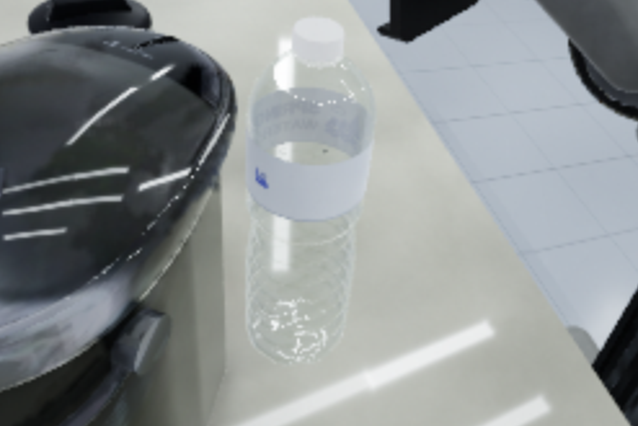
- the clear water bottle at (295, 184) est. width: 8.2 centimetres
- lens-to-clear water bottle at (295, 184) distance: 44.6 centimetres
